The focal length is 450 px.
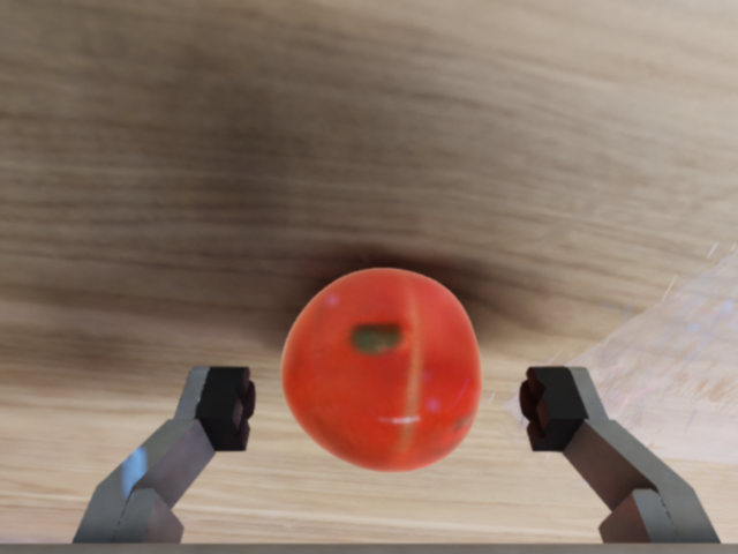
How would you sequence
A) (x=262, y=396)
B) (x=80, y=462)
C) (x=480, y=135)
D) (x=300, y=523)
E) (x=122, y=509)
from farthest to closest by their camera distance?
(x=300, y=523) > (x=80, y=462) > (x=262, y=396) > (x=480, y=135) > (x=122, y=509)

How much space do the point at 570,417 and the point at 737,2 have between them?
9.8 cm

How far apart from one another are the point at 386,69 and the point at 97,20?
0.064m

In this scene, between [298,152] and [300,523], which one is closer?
[298,152]

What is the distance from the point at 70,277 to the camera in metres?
0.148

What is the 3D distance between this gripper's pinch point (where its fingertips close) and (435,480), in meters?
0.157

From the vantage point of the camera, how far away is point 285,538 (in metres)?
0.321

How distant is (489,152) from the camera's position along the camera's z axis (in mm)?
118

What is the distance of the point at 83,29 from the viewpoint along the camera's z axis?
0.098 metres

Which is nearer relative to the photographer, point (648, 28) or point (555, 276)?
point (648, 28)

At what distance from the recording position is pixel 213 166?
0.121m

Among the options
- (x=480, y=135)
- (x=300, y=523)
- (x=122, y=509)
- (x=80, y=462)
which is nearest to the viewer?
(x=122, y=509)

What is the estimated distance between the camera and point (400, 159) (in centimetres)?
12.0

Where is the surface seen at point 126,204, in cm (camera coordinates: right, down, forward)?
(-7.0, -2.1, 12.9)

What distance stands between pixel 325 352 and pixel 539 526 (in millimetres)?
276

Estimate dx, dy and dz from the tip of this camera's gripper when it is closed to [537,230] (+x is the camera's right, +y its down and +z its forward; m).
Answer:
(0.046, -0.042, 0.006)

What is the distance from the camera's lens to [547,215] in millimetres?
132

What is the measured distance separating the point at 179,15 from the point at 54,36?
2.9 centimetres

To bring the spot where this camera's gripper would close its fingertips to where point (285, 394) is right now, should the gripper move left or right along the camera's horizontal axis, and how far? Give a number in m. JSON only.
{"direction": "left", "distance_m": 0.028}

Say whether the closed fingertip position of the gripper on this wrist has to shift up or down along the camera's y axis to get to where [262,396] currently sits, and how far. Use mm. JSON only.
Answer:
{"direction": "down", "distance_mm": 24}

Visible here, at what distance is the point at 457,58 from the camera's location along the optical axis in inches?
4.03

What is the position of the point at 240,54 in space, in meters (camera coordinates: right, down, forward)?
(-0.029, -0.050, 0.102)

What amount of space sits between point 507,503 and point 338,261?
22.1cm

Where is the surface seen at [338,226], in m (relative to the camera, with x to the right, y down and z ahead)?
(-0.009, -0.015, 0.134)

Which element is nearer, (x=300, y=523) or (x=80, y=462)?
(x=80, y=462)

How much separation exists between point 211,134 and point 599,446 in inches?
4.84

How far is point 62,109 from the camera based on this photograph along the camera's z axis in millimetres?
110
